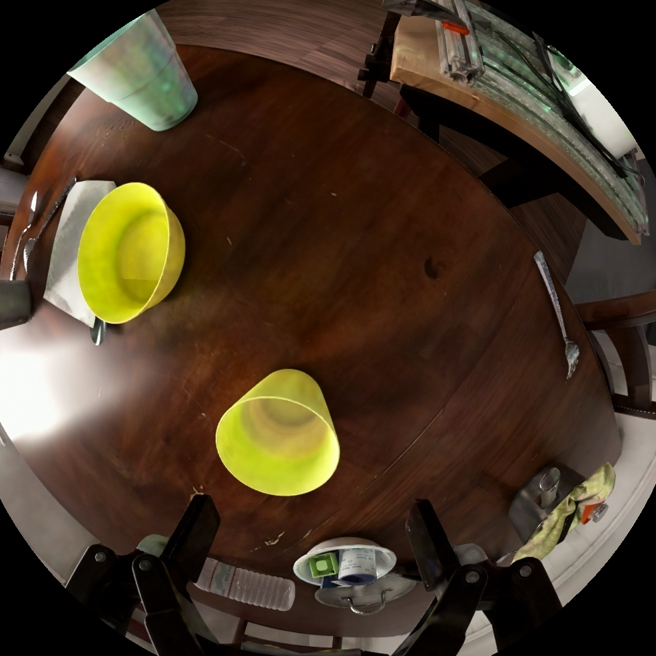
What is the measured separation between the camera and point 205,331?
0.208 metres

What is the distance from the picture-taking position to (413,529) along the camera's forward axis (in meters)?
0.077

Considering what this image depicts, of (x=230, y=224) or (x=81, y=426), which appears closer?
(x=230, y=224)

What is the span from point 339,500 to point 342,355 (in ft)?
0.571

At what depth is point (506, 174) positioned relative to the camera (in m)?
0.312

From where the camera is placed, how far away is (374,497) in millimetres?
240

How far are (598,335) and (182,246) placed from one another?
125.6cm

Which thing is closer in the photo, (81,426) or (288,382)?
(288,382)

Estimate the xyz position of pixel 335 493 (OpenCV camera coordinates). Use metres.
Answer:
(0.009, 0.183, 0.237)

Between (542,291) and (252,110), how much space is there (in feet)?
1.202

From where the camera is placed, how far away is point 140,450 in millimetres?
226

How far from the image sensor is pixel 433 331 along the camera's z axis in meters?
0.214

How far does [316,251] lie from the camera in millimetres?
202

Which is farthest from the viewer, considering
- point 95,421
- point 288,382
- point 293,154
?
point 95,421

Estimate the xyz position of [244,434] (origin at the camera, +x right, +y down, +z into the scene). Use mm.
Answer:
(-63, 80, 171)

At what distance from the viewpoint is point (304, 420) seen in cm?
21.9

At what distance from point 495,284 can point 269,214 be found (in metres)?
0.224
